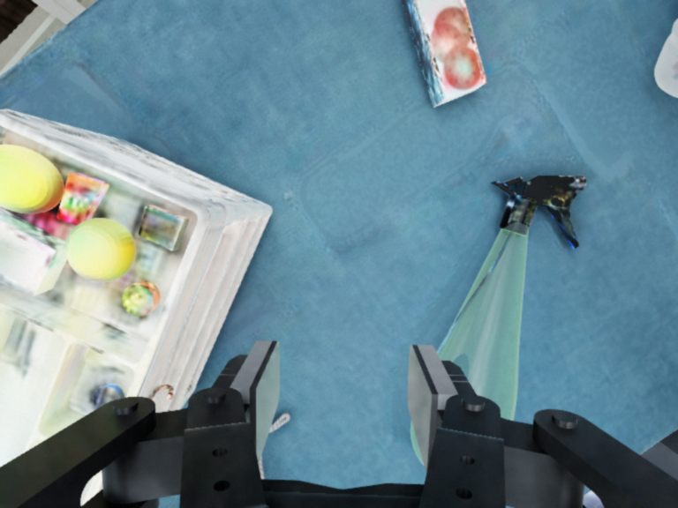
<question>Let me know the depth of point (111, 500). Reply in plain English.</question>
<answer>Approximately 10 cm.</answer>
<question>Is the yellow lemon at (101, 250) farther from the camera than point (430, 284), or is it the other way around? Reply in plain English.</question>
<answer>Point (430, 284) lies farther out.</answer>
<question>Tell me how far into the scene point (468, 141) sits, measured from the camera. Reply in plain English.</question>
<answer>Its depth is about 48 cm.</answer>
<question>Straight-line distance, the yellow lemon at (101, 250) to point (425, 298)? Reply in plain English.</question>
<answer>Close to 33 cm.</answer>
<question>How far is point (136, 120) to point (468, 141)? Reply in plain English.</question>
<answer>I'd say 33 cm.</answer>
